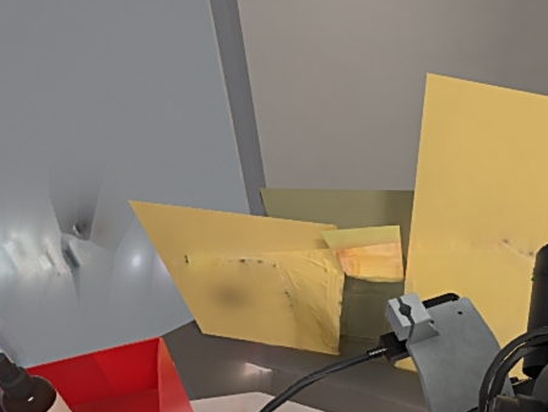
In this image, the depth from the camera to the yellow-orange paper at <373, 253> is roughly 811 mm.
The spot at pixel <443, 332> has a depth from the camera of 274 mm.
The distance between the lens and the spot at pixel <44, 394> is 462 mm.
